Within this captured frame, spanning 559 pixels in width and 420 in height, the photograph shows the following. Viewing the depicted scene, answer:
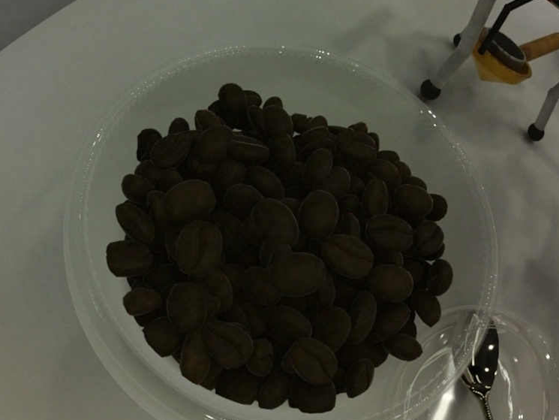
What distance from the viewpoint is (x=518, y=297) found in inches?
6.51

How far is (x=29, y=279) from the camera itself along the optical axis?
0.390 feet

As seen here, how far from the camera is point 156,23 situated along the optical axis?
20.5 cm

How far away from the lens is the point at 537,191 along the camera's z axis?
0.208 meters

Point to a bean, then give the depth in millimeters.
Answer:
[322, 362], 60 millimeters

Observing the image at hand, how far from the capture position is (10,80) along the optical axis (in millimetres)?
160

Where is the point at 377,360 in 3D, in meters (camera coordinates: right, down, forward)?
(0.020, 0.031, 0.070)

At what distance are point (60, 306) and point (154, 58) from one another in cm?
14.2

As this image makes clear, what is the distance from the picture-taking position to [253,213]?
72mm

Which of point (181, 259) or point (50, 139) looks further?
point (50, 139)

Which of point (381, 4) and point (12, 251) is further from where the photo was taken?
point (381, 4)

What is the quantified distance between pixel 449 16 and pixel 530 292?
26.7 cm

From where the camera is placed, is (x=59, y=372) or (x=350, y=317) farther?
(x=59, y=372)

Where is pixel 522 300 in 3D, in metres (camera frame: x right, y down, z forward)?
(0.129, 0.049, 0.165)

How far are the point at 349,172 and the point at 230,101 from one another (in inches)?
1.31

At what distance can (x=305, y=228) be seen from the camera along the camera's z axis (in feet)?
0.239

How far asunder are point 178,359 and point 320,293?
0.031 m

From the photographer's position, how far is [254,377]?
0.208ft
